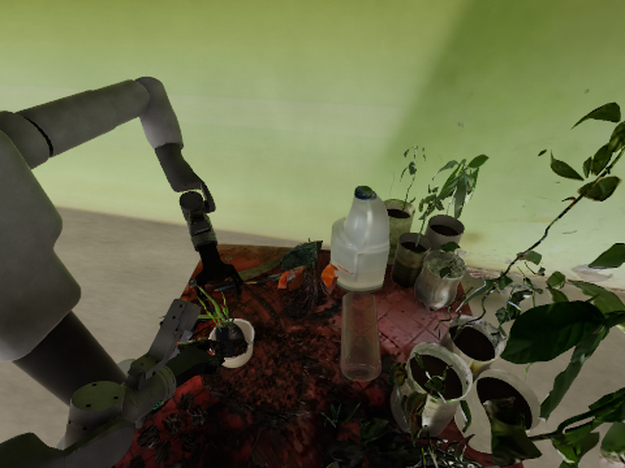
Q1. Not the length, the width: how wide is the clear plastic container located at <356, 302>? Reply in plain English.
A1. I'd estimate 8.3 centimetres.

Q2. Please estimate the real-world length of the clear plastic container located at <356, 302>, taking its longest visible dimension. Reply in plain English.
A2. Roughly 20.2 centimetres.

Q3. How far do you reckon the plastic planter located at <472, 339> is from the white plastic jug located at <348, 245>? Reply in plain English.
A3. About 33.1 centimetres apart.

